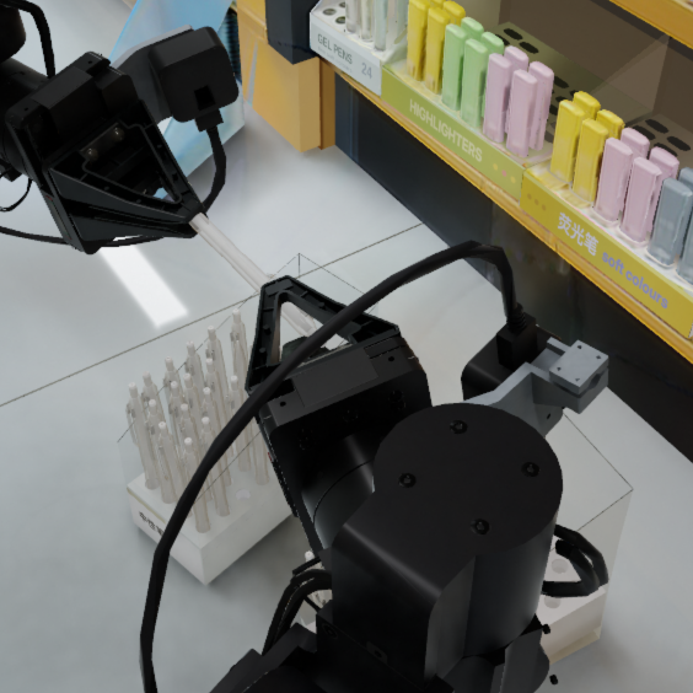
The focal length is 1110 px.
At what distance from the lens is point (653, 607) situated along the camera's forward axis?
2.426 feet

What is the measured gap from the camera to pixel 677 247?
751 millimetres

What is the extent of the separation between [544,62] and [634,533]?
399mm

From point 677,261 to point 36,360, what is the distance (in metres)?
0.499

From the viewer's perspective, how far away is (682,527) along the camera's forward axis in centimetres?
78.5

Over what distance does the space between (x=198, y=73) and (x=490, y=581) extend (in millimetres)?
396

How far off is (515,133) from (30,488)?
441 millimetres

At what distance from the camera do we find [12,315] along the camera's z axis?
3.059ft

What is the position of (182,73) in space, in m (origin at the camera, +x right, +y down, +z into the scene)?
(-0.093, -0.154, 0.625)

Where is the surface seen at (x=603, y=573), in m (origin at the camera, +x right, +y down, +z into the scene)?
(0.081, 0.072, 0.355)

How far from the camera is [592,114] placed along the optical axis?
779 mm

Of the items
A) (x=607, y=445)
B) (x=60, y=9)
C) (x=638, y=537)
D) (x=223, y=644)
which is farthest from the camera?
(x=60, y=9)

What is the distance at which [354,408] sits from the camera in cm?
42.6

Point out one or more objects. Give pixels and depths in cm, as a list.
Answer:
- marker (581,187): 79.2 cm

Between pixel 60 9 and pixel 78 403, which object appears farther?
pixel 60 9

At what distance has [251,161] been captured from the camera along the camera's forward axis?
1.088m

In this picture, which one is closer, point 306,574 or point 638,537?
point 306,574

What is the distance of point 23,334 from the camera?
0.916 metres
